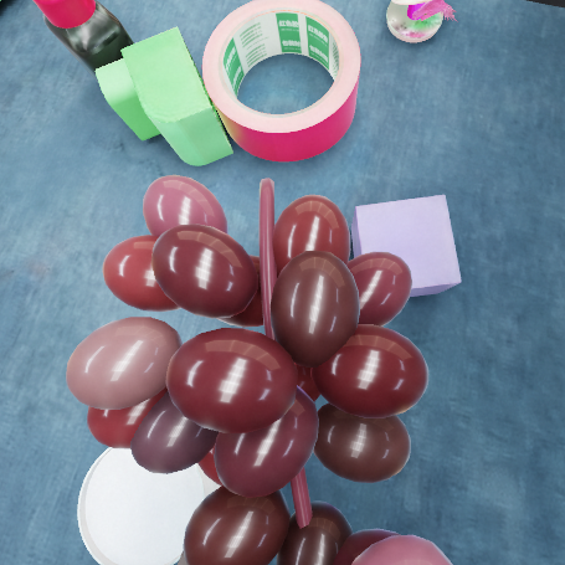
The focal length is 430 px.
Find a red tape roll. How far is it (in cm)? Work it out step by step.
Position in the image: (340, 56)
Endpoints: (203, 78), (358, 78)
Span in pixels = 358 - 203 = 155 px
Actual span ≈ 9.8 cm
Depth = focal length · actual span / span in pixels = 430 · 9.8 / 155 = 27.2 cm
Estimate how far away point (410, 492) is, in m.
0.250
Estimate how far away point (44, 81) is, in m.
0.333
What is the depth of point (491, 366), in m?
0.263
